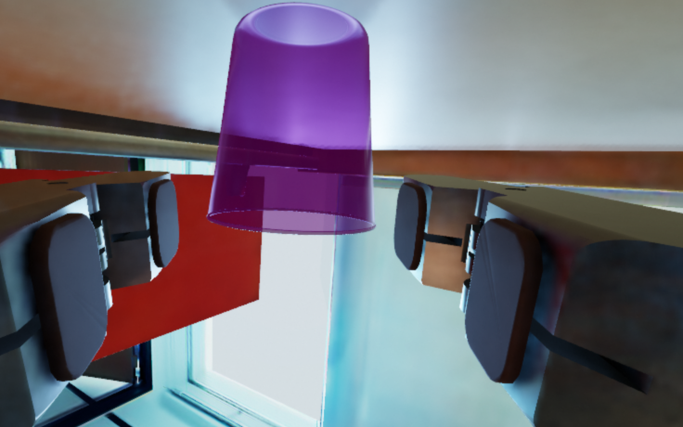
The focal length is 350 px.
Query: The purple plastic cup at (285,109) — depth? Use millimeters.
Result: 128 mm or so.
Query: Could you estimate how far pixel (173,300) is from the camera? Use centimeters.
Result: Depth: 63.1 cm.
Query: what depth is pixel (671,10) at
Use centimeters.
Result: Depth: 14.8 cm.
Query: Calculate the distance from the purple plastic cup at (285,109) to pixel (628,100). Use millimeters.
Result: roughly 276 mm
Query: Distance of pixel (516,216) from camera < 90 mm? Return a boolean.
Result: true
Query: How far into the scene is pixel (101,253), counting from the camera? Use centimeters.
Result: Maybe 8.7 cm.
